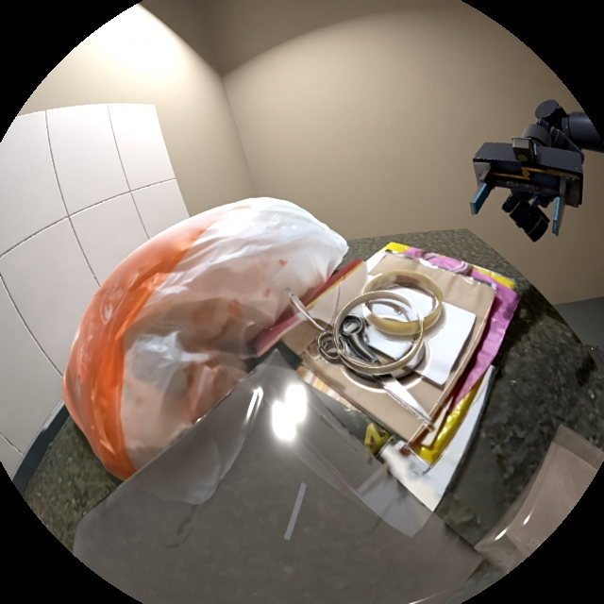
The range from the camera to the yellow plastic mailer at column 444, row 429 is 0.15 m.
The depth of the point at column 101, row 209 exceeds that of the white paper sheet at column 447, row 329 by 0.17 m.
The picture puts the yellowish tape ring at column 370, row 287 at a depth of 0.29 m.
